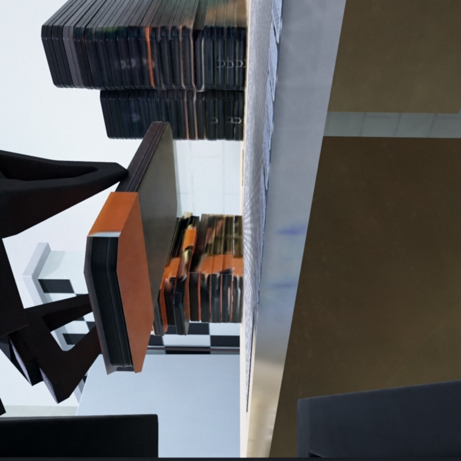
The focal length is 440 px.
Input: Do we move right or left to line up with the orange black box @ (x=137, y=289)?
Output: left
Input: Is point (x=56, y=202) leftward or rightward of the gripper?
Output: left
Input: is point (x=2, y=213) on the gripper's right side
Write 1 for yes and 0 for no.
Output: 0
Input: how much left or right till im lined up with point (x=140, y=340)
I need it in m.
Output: left 0.05 metres
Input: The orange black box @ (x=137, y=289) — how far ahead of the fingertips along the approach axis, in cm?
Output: 12 centimetres
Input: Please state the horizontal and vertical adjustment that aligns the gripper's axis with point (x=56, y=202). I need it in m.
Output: left 0.08 metres / up 0.06 metres
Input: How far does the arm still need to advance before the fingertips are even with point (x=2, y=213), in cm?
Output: 8 centimetres
